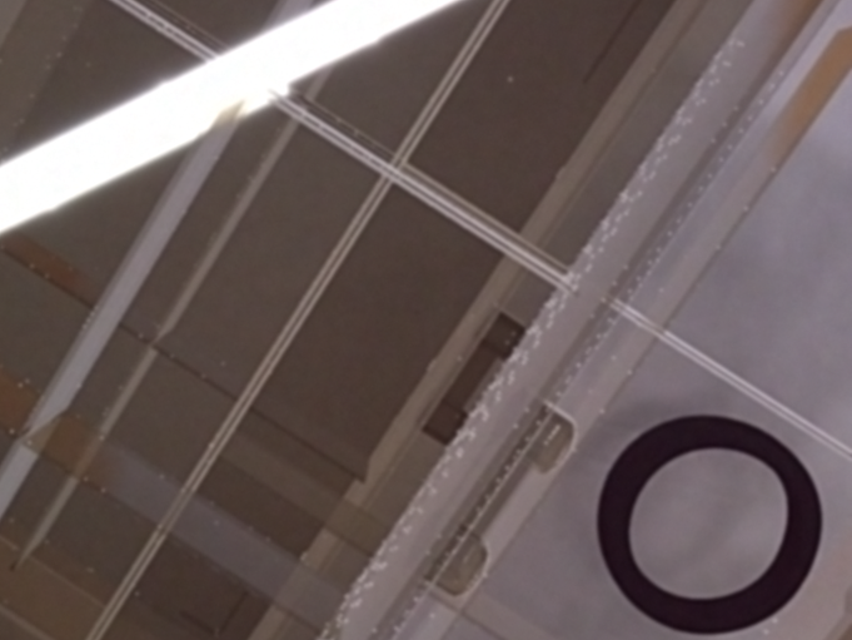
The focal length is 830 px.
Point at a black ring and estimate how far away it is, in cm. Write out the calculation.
Position in the image: (619, 482)
Edge pixels: (602, 490), (814, 561)
Size in pixels = sqrt((814 - 602)^2 + (561 - 490)^2) = 224 px
Physical size ≈ 4.5 cm
Depth = focal length * physical size / size in pixels = 830 * 4.5 / 224 = 16.7 cm
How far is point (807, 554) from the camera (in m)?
0.173
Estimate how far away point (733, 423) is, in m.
0.174
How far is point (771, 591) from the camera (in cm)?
17.6
